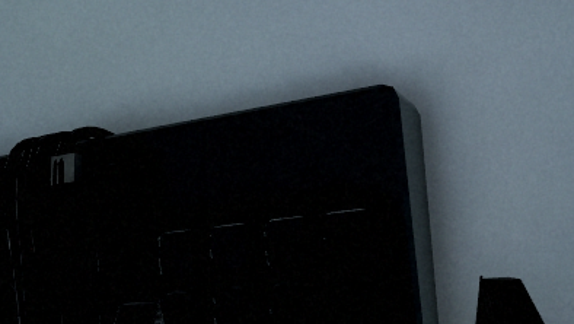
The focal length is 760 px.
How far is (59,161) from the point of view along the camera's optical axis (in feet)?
0.834

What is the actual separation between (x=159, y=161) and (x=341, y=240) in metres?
0.074

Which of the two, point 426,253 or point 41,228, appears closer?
point 426,253

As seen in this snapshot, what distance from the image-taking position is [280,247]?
223mm

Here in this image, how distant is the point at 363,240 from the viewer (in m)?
0.212

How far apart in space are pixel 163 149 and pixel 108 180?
0.021 meters

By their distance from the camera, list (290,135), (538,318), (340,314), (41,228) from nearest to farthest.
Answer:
(538,318), (340,314), (290,135), (41,228)

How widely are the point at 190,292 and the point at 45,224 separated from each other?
55mm

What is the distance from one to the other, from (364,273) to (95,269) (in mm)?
96

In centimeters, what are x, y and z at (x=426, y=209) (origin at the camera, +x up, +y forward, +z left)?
(-1.5, 23.3, -4.3)

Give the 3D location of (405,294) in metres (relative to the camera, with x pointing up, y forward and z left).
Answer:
(-0.037, 0.214, -0.034)

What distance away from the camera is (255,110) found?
0.241m

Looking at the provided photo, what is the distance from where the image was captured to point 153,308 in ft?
0.544

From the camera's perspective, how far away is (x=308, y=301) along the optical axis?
218 millimetres

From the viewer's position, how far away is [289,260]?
0.222 meters

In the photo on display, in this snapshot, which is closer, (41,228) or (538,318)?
(538,318)

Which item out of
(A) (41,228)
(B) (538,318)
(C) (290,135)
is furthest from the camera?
(A) (41,228)

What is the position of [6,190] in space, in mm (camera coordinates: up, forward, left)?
(-10, 262, 97)

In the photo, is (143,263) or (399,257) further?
(143,263)

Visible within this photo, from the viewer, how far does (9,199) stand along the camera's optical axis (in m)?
0.261

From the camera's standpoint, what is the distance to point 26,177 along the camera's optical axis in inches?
10.17

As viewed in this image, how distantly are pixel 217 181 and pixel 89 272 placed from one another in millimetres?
55
